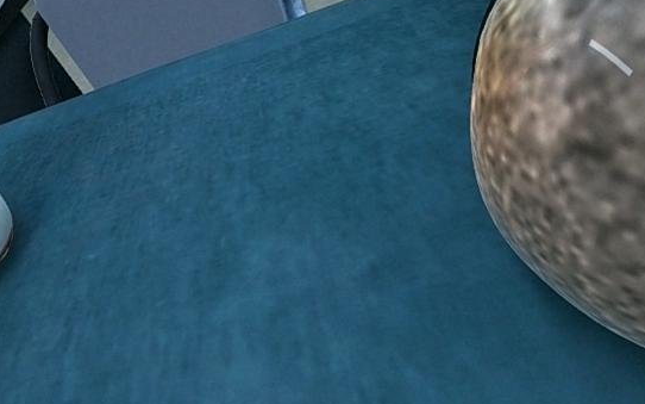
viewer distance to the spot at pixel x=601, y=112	2.7 in
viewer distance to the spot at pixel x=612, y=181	2.7 in
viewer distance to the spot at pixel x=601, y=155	2.7 in
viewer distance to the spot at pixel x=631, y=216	2.7 in
